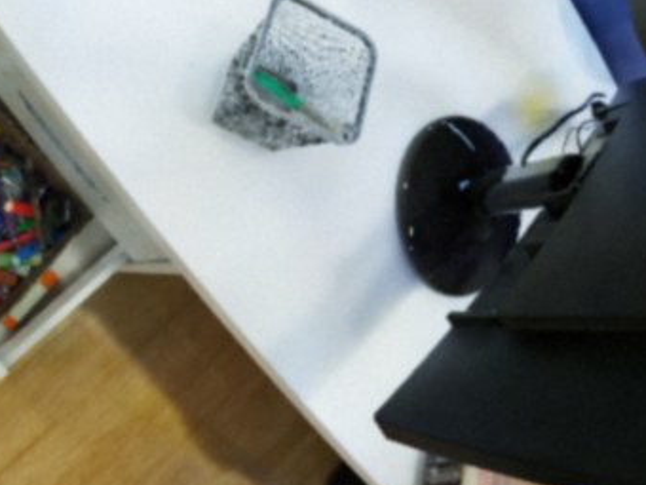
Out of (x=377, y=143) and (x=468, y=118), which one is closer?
(x=377, y=143)

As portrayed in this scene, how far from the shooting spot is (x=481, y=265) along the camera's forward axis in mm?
616

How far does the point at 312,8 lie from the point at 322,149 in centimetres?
15.6

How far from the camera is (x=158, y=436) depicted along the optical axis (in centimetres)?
116.1

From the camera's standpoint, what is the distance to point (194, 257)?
0.460m

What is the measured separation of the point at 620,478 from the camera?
243 millimetres

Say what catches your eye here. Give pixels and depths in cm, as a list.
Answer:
- grey mesh pen cup [261, 105]: 37.5 cm

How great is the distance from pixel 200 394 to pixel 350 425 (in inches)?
29.78

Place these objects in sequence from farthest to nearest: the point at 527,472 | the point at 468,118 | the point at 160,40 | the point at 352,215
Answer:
the point at 468,118 → the point at 352,215 → the point at 160,40 → the point at 527,472

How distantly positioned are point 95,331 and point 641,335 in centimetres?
103.0

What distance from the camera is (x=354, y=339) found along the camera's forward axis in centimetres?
54.5

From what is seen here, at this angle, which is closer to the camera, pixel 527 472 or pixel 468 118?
pixel 527 472

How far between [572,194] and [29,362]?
100.7 cm

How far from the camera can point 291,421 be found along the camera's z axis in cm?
134.2

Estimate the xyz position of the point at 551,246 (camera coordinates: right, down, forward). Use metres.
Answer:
(0.179, 0.007, 0.424)

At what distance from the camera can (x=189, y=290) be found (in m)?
1.213

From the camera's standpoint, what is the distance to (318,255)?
20.69 inches

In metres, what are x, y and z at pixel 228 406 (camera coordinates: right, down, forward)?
(-0.203, 0.375, 1.254)
